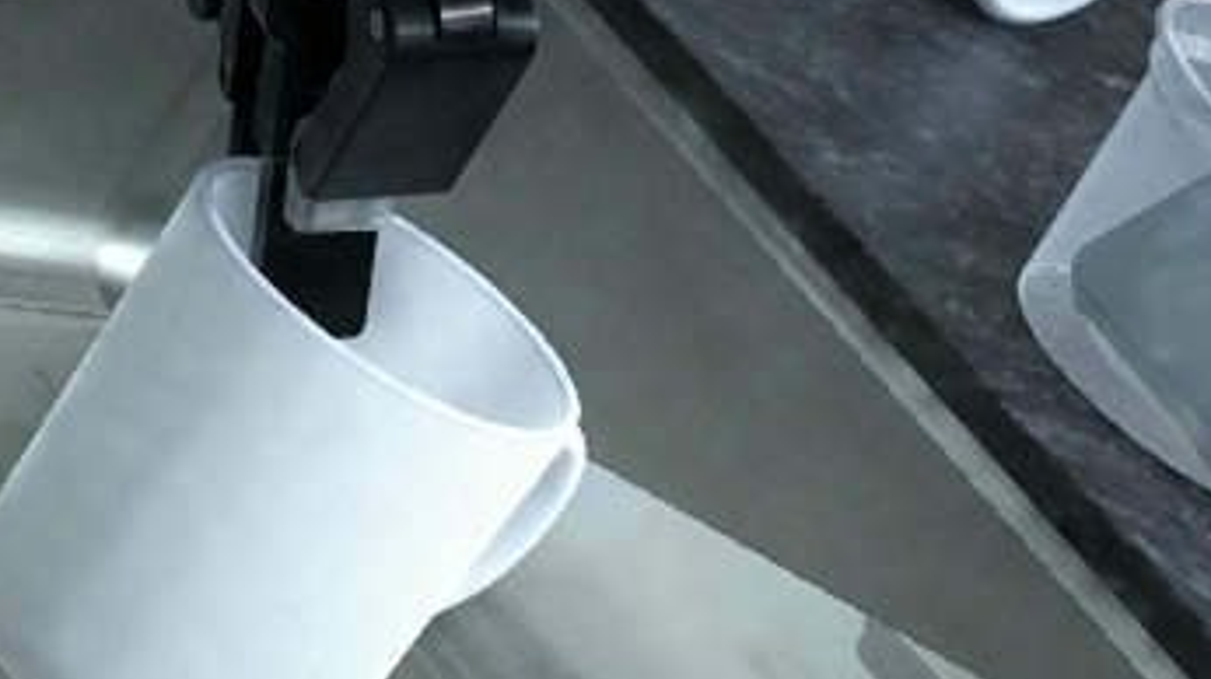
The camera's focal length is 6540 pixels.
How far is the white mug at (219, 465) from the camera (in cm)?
113.9
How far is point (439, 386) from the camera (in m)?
1.178
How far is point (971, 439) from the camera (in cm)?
150.9
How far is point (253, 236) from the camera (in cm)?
116.1
